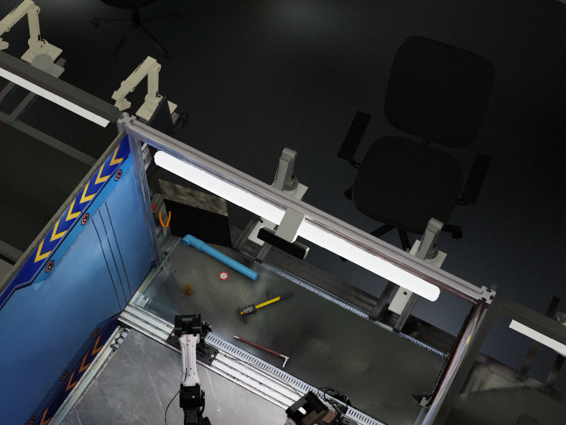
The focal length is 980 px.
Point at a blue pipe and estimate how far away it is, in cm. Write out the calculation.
Location: (221, 258)
Edge pixels: (183, 237), (257, 275)
Span in pixels = sqrt((257 - 183)^2 + (275 - 237)^2) = 83 px
Actual span: about 34.6 cm
Distance = focal length * actual span / span in pixels = 980 * 34.6 / 83 = 408.5 cm
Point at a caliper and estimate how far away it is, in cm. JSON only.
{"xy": [251, 308], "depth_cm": 388.9}
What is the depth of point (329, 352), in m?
3.837
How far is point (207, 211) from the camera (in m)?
4.114
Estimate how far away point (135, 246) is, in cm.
367.4
